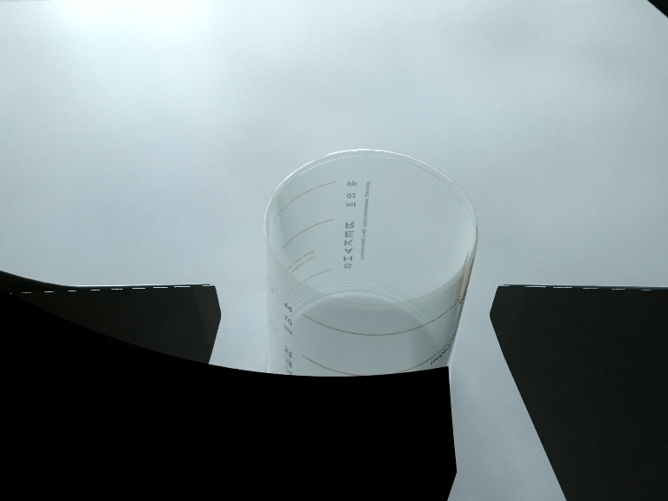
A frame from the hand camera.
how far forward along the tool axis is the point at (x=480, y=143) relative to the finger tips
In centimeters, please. 23.6 cm along the approach axis.
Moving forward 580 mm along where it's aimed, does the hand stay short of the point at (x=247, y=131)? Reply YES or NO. NO.
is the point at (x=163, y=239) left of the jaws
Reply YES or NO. YES.
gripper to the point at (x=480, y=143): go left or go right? Right for the point at (x=480, y=143).
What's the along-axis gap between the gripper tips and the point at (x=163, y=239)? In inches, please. Roughly 5.6 in ahead of the tips.
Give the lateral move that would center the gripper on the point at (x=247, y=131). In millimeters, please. Probably 73 mm left.
